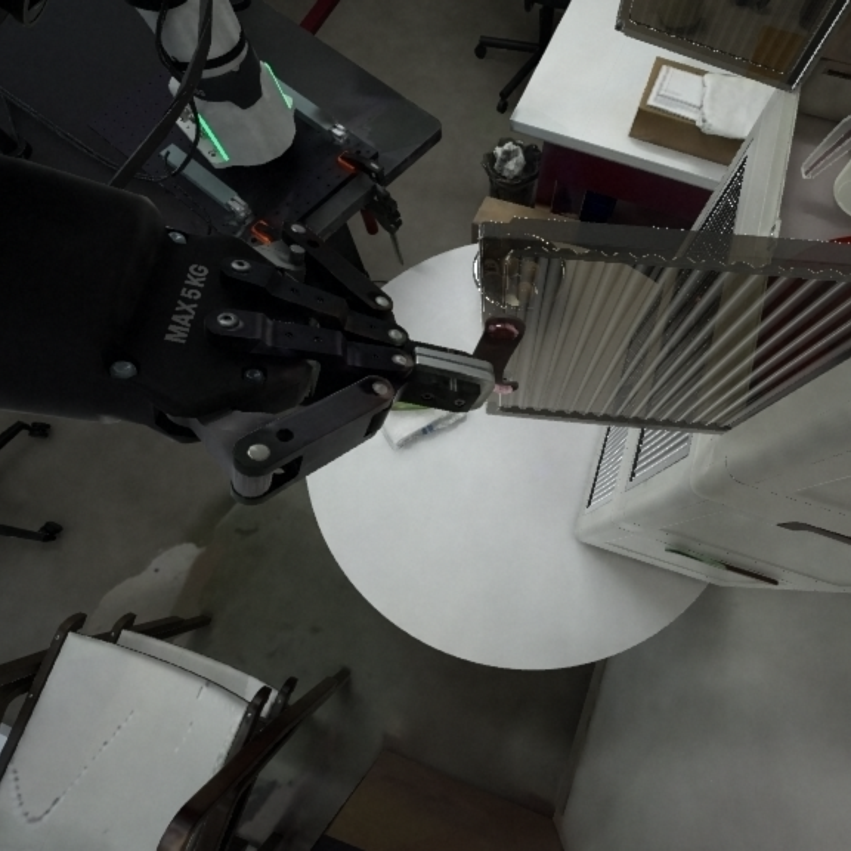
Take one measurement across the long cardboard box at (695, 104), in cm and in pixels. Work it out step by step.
True span ~ 20.1 cm
Endpoints: (682, 151), (706, 70)
Span in the image = sqrt((706 - 682)**2 + (151 - 70)**2) = 84 px
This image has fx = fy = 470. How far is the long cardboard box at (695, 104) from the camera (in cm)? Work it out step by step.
Depth = focal length * true span / span in the image = 470 * 20.1 / 84 = 112.5 cm
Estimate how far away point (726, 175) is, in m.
0.605
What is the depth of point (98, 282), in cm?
12.4
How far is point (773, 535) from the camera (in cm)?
44.6
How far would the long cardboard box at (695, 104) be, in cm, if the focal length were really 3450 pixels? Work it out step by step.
Depth = focal length * true span / span in the image = 3450 * 20.1 / 84 = 825.5 cm
